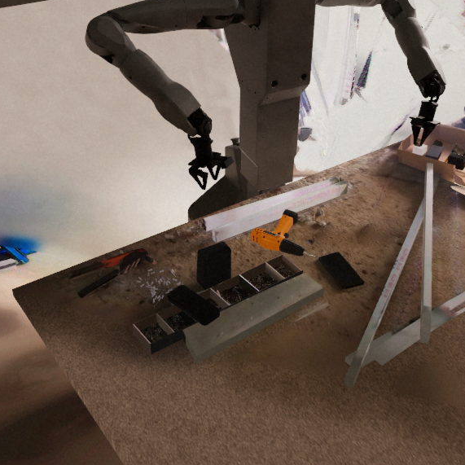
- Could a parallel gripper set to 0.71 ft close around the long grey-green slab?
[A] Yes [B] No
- A
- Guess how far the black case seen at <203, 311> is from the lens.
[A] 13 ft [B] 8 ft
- B
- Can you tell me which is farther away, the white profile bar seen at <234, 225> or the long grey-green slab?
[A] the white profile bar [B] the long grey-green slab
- A
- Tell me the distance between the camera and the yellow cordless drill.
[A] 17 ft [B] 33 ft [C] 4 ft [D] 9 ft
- D
